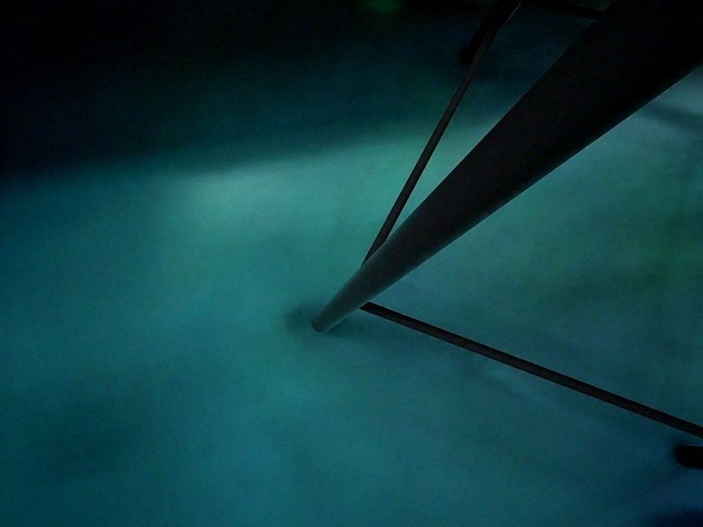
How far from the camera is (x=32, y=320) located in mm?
334

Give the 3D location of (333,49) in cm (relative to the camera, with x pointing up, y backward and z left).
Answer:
(26.2, -41.2, 2.2)

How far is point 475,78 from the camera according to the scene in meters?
0.406

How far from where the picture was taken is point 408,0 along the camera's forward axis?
430 mm

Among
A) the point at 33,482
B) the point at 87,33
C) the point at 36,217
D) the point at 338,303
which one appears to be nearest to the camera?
the point at 338,303

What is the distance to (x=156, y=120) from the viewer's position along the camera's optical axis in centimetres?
38.6

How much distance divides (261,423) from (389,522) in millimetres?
145

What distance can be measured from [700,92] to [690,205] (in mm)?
153

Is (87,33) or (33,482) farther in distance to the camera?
(87,33)

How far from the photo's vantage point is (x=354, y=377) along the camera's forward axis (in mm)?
327

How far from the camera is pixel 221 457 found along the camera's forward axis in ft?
1.017

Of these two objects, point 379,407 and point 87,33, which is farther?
point 87,33

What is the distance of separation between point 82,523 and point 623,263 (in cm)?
57.8

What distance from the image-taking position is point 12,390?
32.0 centimetres

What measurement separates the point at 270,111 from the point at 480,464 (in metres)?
0.430

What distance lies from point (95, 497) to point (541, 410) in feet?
1.370

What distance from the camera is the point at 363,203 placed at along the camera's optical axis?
0.368 metres

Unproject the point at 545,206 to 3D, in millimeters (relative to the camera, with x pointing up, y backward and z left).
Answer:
(62, -370, -214)

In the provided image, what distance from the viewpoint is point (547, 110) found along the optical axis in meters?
0.076

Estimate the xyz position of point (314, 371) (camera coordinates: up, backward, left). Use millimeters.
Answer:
(-105, -328, 36)

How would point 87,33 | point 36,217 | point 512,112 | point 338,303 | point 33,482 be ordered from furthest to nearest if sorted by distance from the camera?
point 87,33 → point 36,217 → point 33,482 → point 338,303 → point 512,112

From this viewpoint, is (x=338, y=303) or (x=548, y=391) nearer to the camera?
(x=338, y=303)

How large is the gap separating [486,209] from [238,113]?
36.6cm
